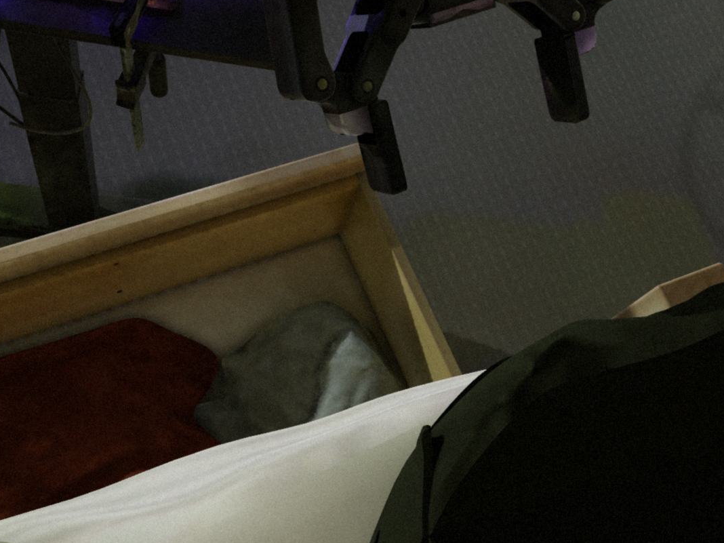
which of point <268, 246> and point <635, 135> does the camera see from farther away point <635, 135>
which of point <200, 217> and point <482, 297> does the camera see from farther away point <482, 297>
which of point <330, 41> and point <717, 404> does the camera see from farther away point <330, 41>
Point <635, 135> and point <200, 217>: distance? 1.31 m
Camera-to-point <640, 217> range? 1.93 m
